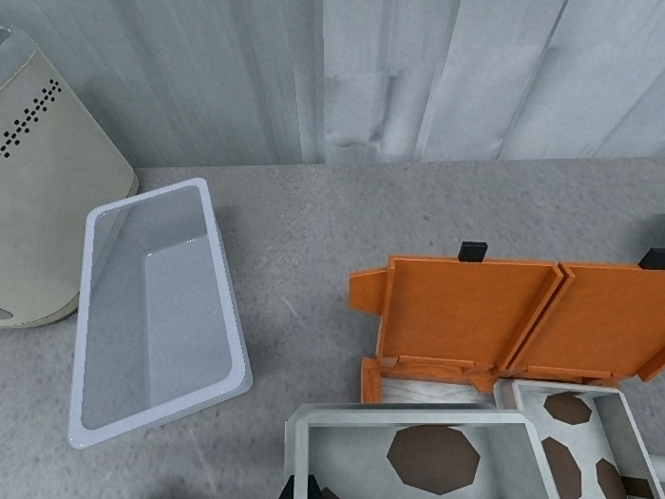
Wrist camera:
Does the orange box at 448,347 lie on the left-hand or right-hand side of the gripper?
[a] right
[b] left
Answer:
[a] right
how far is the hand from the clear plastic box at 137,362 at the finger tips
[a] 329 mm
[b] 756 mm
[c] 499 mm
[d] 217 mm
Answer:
[d] 217 mm
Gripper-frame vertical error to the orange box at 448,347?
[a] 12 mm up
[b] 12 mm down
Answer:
[b] 12 mm down
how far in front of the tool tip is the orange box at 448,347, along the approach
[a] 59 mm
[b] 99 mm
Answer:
[b] 99 mm
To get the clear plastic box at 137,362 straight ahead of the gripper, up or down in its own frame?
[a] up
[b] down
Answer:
[b] down
